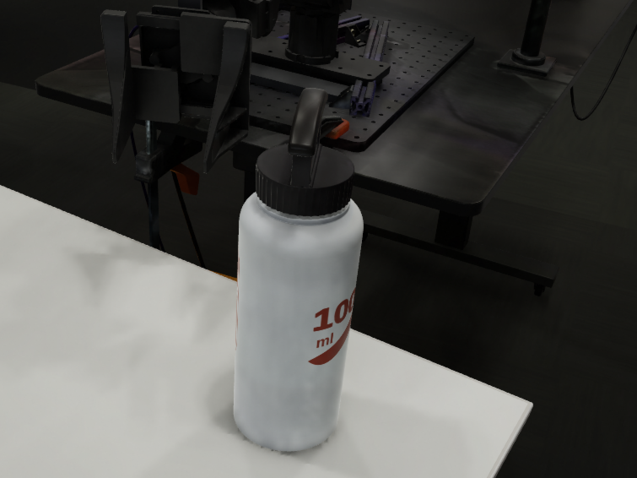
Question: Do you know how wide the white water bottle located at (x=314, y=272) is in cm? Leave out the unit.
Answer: 8.7

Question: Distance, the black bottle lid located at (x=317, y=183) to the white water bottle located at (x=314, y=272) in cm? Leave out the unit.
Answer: 6.2

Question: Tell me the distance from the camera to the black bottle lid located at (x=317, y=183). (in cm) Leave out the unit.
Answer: 54.9

